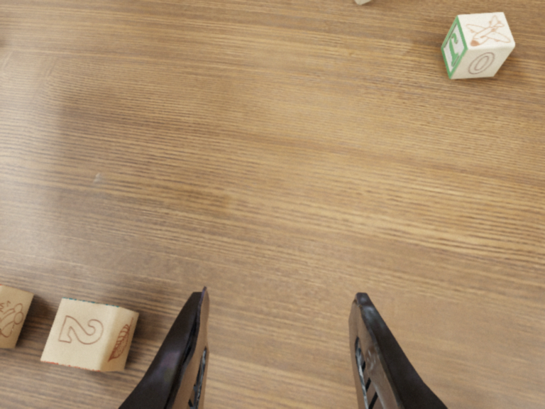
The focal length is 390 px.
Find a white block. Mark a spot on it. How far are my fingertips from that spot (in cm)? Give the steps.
Where the fingertips would meet: pixel (279, 303), depth ≈ 11.8 cm
White block: pixel (475, 47), depth ≈ 24.2 cm
Forward = object depth - fingertip depth = 24.2 - 11.8 = 12.4 cm
Right of the fingertips ≈ 12.5 cm
Down from the fingertips ≈ -12.8 cm
Total distance = sqrt(forward^2 + right^2 + down^2) = sqrt(12.4^2 + 12.5^2 + (-12.8)^2) = 21.8 cm
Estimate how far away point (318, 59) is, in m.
0.280
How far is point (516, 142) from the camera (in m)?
0.249
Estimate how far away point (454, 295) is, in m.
0.214
